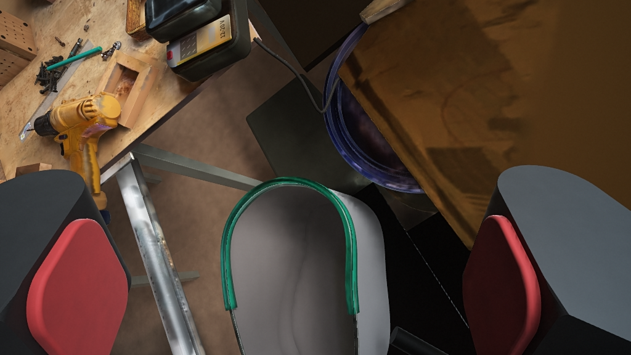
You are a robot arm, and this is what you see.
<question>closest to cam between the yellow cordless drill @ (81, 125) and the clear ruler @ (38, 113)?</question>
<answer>yellow cordless drill</answer>
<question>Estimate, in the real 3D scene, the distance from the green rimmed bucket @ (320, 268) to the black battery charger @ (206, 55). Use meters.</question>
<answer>0.472</answer>
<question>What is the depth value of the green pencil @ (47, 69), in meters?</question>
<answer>0.660</answer>
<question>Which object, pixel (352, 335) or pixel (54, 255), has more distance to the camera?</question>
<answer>pixel (352, 335)</answer>
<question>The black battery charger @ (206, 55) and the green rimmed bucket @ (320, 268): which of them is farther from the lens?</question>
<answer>green rimmed bucket</answer>
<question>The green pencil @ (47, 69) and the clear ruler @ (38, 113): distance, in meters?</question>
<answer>0.084</answer>
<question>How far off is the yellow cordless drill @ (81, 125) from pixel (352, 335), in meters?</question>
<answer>0.597</answer>
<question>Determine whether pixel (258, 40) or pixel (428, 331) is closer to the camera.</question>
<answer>pixel (258, 40)</answer>
